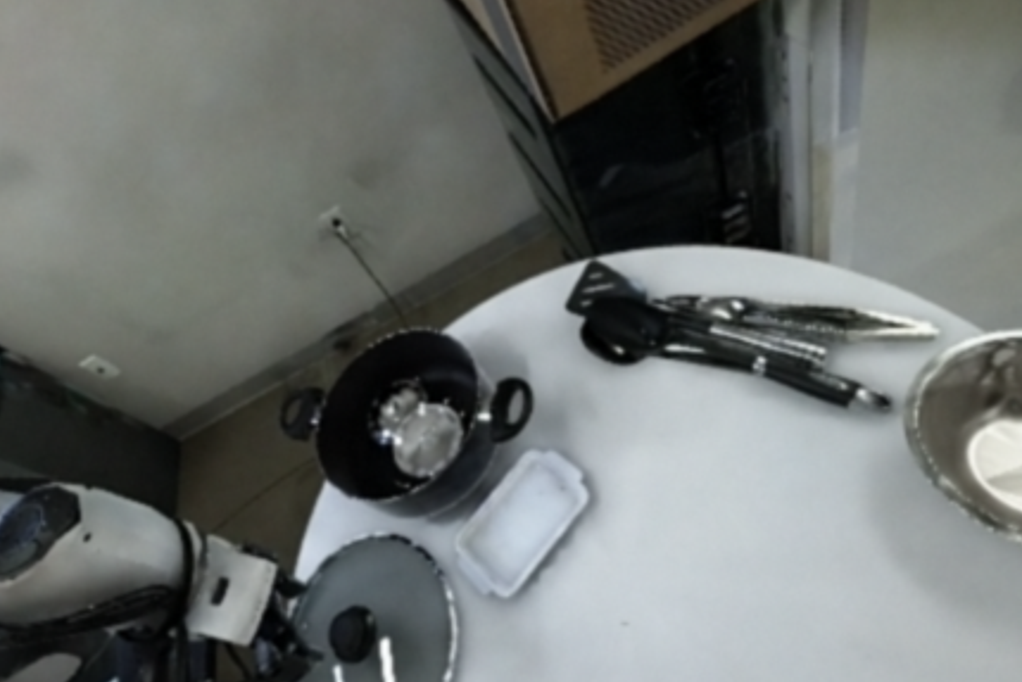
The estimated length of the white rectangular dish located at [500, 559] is 7.1 in.
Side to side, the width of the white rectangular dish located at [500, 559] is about 3.9 in.
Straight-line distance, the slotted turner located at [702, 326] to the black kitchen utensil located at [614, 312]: 4.3 in.
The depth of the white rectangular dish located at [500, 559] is 28.4 in.
